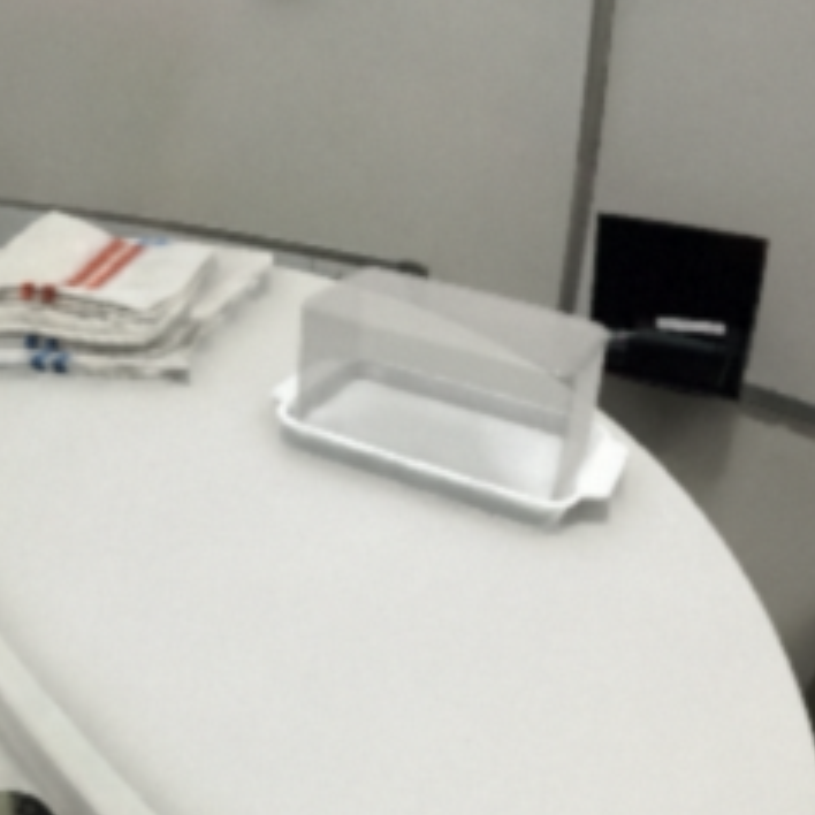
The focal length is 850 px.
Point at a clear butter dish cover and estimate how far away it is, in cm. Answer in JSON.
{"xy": [492, 357], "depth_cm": 35.3}
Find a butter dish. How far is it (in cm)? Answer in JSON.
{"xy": [488, 499], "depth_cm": 38.2}
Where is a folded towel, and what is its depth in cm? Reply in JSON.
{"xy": [105, 298], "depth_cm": 46.0}
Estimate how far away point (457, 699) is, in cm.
29.3
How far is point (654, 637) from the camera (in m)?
0.32
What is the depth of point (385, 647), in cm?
31.4
